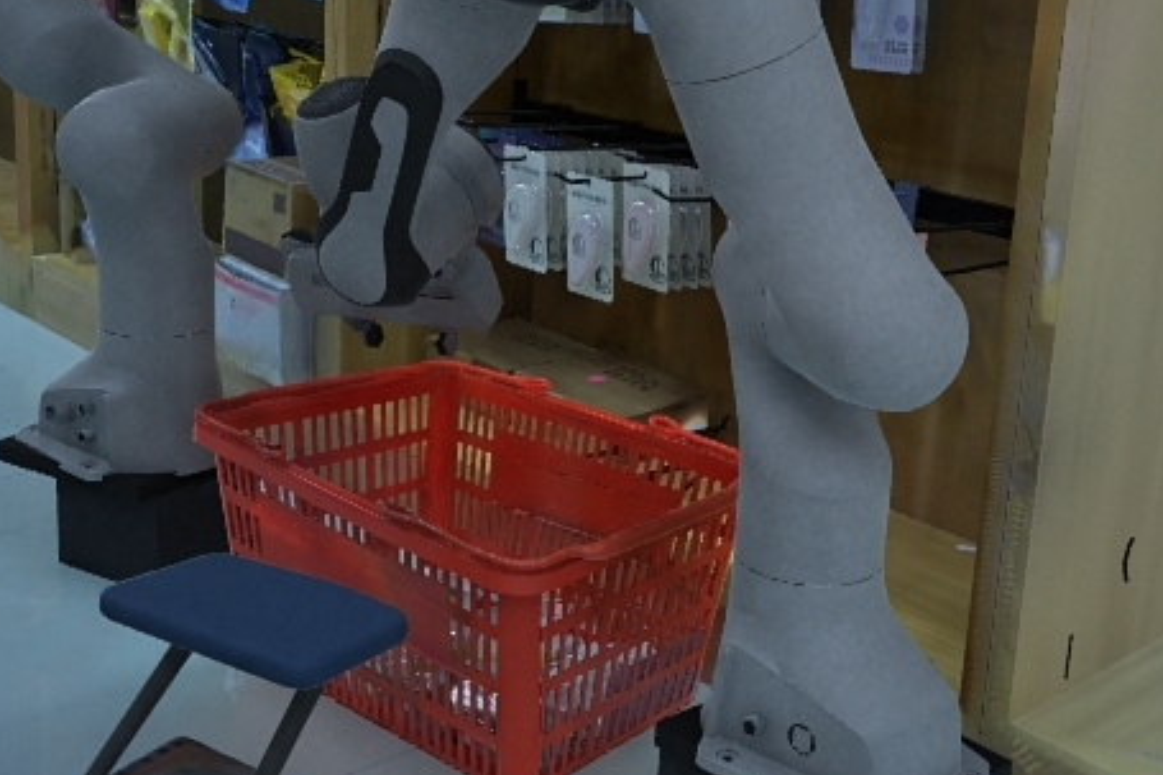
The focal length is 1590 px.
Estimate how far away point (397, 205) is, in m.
1.220
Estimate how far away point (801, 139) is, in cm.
101.6
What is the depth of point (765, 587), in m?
1.124
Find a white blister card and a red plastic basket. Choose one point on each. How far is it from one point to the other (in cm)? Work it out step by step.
White blister card: at (522, 244), depth ≈ 174.8 cm
Red plastic basket: at (571, 492), depth ≈ 156.0 cm
Difference in the image plane ≈ 26.0 cm
Depth difference = 174.8 - 156.0 = 18.8 cm
Total distance = sqrt(difference in the image plane^2 + depth difference^2) = sqrt(26.0^2 + 18.8^2) = 32.1 cm
